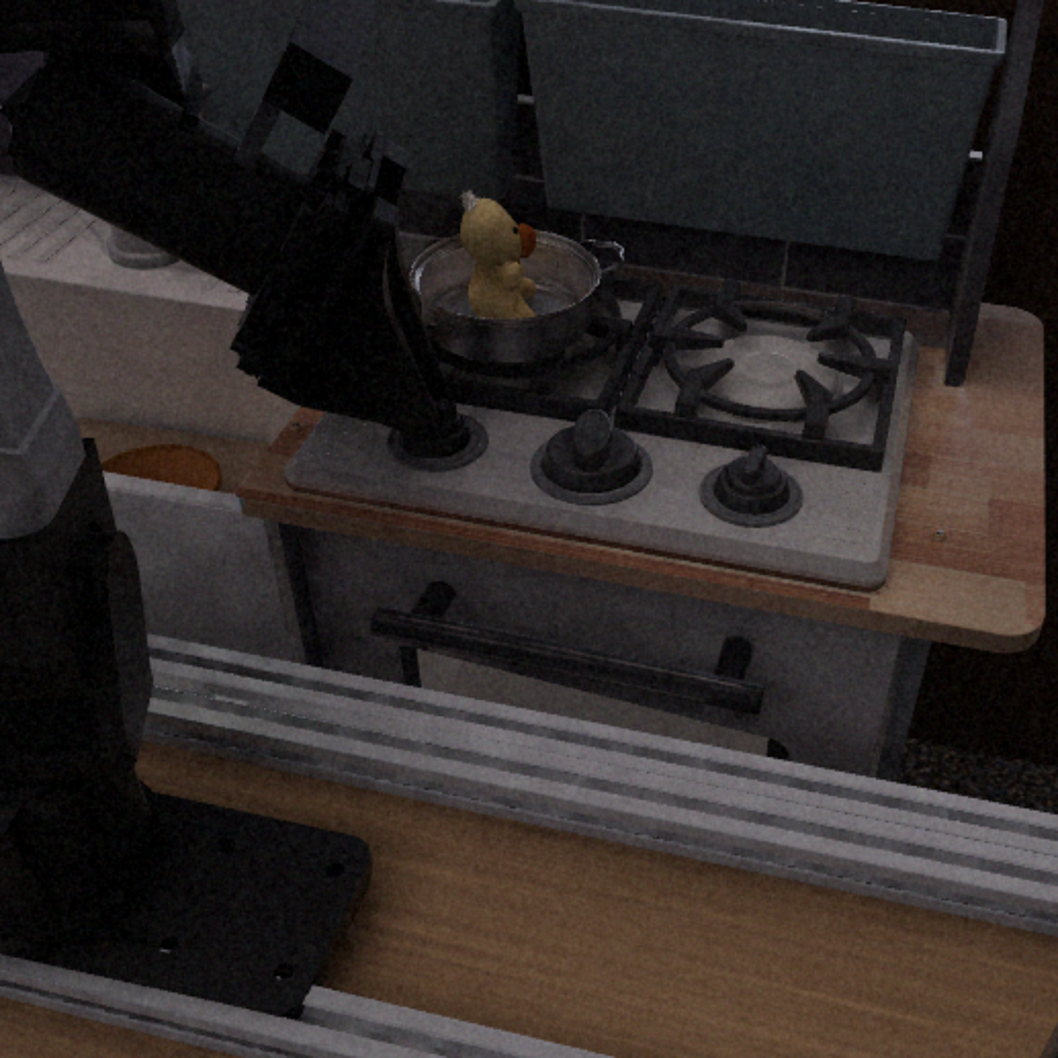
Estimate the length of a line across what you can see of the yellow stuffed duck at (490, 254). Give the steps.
Real span ≈ 3.1 cm
Edges: (468, 254), (529, 254)
Span in pixels = 529 - 468 = 61 px
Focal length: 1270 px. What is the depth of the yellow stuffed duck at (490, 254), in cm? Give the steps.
Depth = focal length × real span / span in pixels = 1270 × 3.1 / 61 = 64.5 cm
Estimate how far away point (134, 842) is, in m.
0.42
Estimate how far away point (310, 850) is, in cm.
44.0
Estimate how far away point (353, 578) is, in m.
0.68
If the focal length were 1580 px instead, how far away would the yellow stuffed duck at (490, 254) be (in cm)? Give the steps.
Depth = focal length × real span / span in pixels = 1580 × 3.1 / 61 = 80.3 cm
